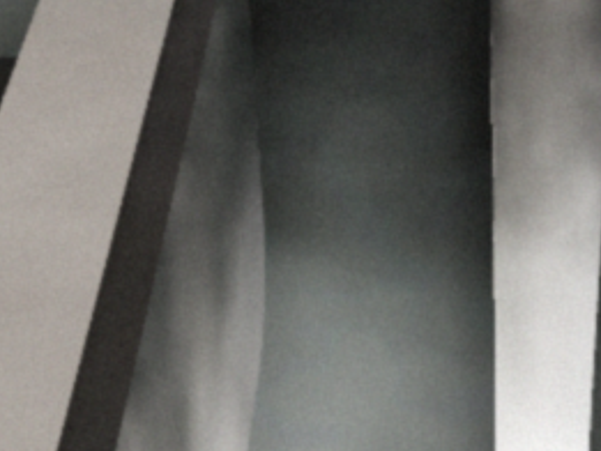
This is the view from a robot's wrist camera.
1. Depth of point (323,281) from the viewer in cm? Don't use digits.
Ten centimetres.
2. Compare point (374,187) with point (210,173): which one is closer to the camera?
Point (210,173).
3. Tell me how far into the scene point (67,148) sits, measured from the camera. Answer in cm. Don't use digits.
Six centimetres.
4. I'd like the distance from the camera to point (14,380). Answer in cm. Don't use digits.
Six centimetres.
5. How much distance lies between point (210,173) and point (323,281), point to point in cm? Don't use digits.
Three centimetres.
